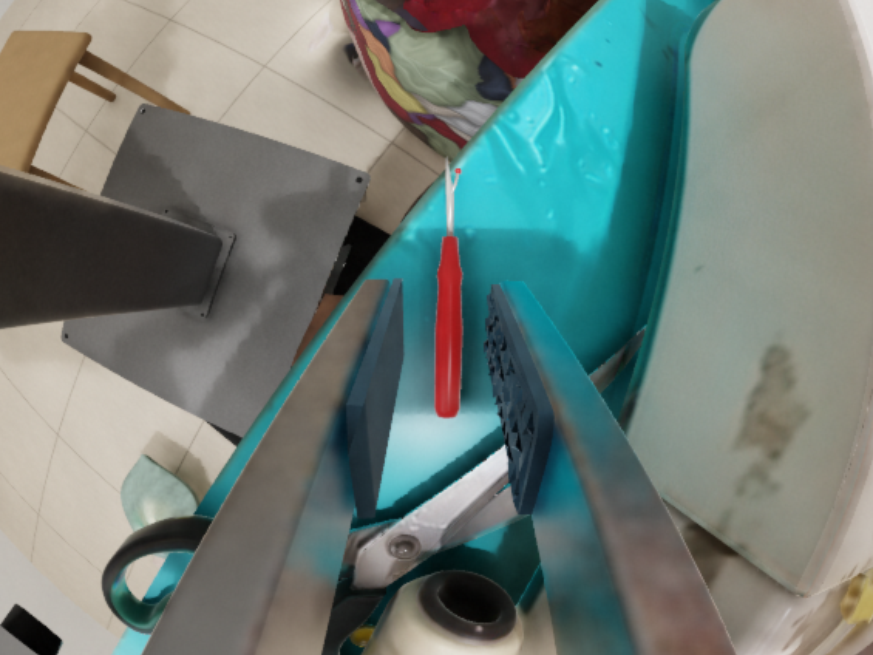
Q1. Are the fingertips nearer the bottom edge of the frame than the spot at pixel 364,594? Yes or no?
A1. no

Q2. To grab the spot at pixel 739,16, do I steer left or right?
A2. right

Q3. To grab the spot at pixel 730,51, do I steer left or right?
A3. right

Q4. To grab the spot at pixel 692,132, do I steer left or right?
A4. right

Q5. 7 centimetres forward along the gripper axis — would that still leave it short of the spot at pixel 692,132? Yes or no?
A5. no

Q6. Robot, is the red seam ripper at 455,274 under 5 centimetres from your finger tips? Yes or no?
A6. yes

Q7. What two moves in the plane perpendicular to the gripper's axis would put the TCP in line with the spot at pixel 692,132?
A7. 8.1 centimetres right and 5.5 centimetres up

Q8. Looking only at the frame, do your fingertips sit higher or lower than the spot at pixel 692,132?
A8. lower

